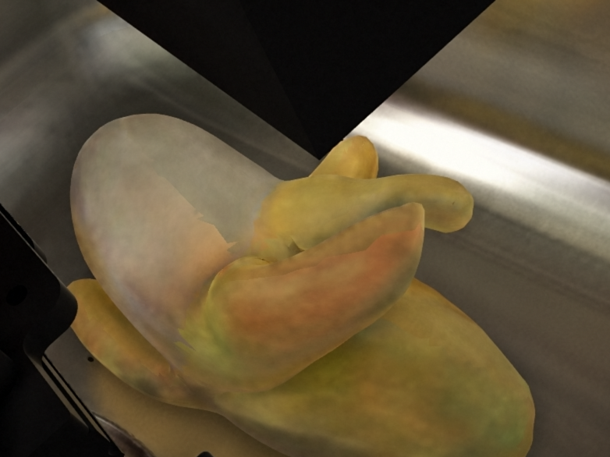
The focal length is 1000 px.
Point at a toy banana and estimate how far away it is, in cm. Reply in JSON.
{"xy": [268, 329], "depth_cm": 20.2}
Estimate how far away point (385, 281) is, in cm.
18.9
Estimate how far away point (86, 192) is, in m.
0.24
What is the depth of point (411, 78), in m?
0.30
